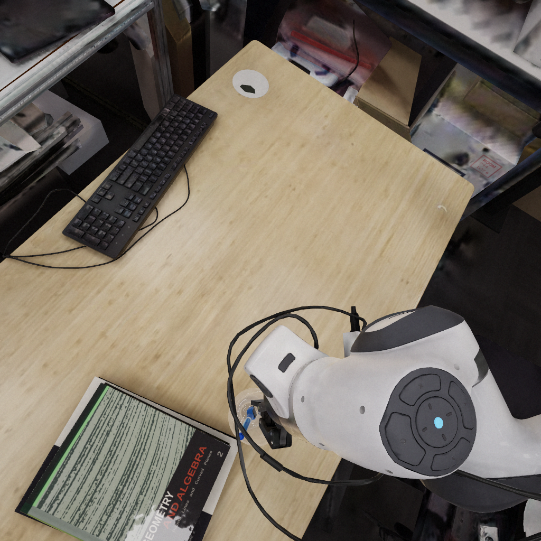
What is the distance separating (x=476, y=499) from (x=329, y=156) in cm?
76.5

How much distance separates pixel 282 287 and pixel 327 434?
18.54 inches

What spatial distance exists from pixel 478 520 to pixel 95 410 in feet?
2.262

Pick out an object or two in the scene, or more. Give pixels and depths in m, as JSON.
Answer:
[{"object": "black keyboard", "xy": [167, 137], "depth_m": 0.775}]

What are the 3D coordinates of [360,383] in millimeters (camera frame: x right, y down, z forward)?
(66, 83, 245)

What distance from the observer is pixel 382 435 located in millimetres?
219

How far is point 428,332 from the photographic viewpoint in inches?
11.32

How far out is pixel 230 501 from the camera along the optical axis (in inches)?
22.94

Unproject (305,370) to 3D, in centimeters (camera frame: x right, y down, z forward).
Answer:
(3.5, 9.9, 33.0)

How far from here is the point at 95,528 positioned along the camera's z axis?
492mm

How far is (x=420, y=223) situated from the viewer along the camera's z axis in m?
0.848

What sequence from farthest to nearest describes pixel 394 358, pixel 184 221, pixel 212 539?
1. pixel 184 221
2. pixel 212 539
3. pixel 394 358

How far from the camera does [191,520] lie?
51.4 cm

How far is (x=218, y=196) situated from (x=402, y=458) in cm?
66.3

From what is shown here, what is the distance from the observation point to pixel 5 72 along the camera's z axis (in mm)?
795

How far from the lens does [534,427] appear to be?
11.56 inches

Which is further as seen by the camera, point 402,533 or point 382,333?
point 402,533

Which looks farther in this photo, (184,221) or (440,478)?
(184,221)
